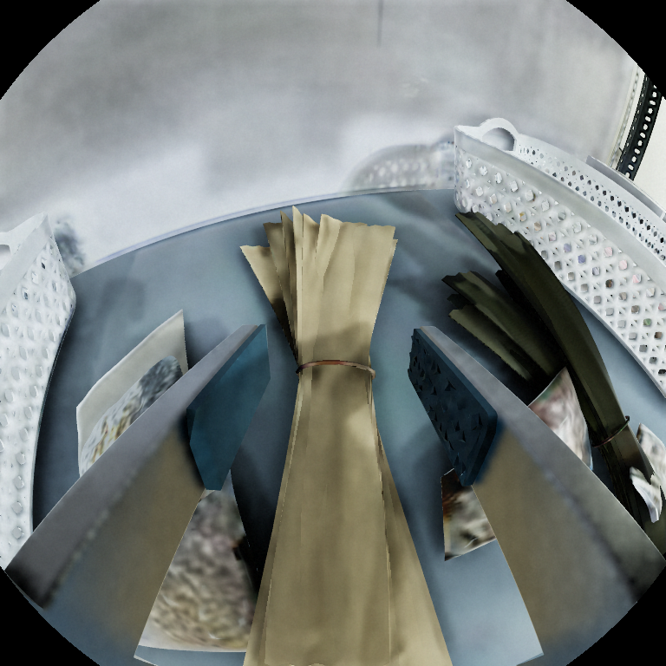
Relative to the camera, is the white basket near x=473, y=184 nearer than pixel x=265, y=364? Reply YES or NO.
NO

Give the depth of pixel x=592, y=416 relative to the camera. (in mm)
approximately 83 millimetres

Is pixel x=412, y=549 farther from the camera than pixel x=531, y=264? Reply YES or NO.
NO

the depth at pixel x=333, y=303? (in mm)
approximately 117 millimetres

Please determine how far apart the white basket near x=473, y=184 and pixel x=412, y=549 are. (in mm)
approximately 219 millimetres

Tell me which of pixel x=356, y=370 and pixel x=547, y=519 sits nearer to the lens.
pixel x=547, y=519

